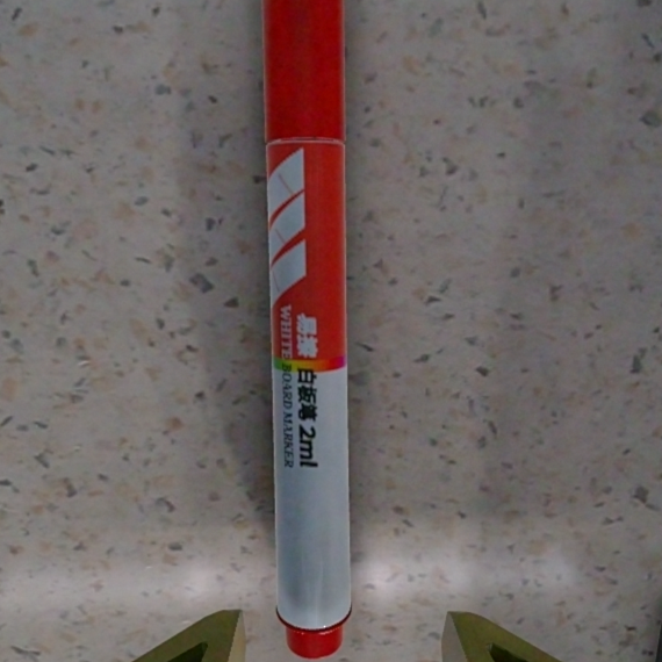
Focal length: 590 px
For pixel (448, 567) and pixel (489, 627), which is farther from the camera? Pixel (448, 567)
Depth of pixel (518, 578) from the viewer? I need it in inches. Don't use digits. Six inches
Along the viewing direction, how far away is pixel (30, 350)? I need it in inches. Don't use digits. Five inches
Where along the depth axis is pixel (631, 386), counting from the camera? I need it in inches. Don't use digits. Five inches
If I'm looking through this camera, how far away is pixel (617, 91)? I need it in inches. Don't use digits. Five inches
In this picture, how far from the camera is pixel (487, 353)? I need it in inches. Don't use digits. Five inches
Checking: how far is pixel (617, 91) from pixel (518, 578)? I need it in inches. Don't use digits. Four inches
